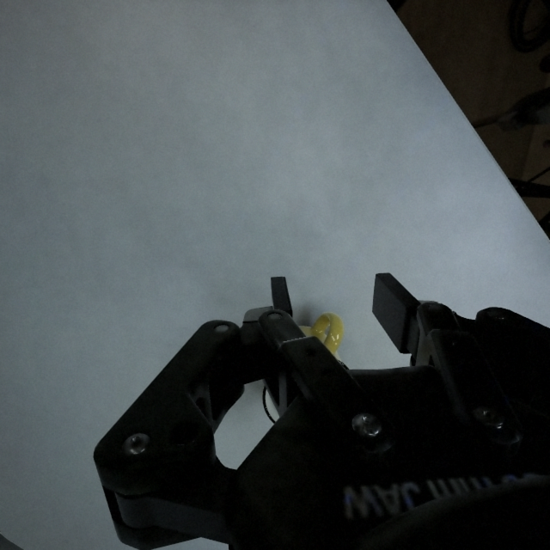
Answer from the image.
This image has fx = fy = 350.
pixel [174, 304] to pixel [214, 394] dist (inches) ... 12.1
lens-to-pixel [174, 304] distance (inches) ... 16.1
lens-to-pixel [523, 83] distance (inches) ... 41.1
